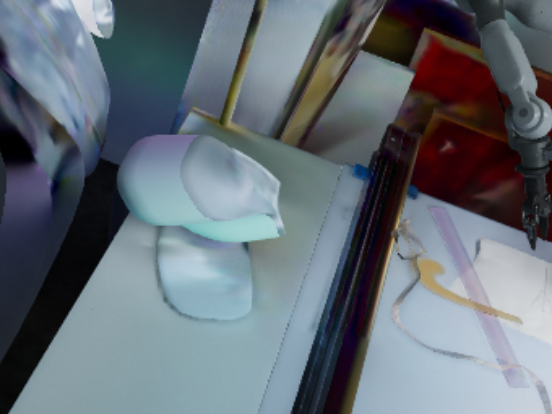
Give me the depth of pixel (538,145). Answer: 8.9 feet
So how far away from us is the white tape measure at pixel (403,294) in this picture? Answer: 9.0 feet
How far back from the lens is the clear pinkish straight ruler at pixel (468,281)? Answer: 9.4 feet
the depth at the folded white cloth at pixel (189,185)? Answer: 8.3 feet
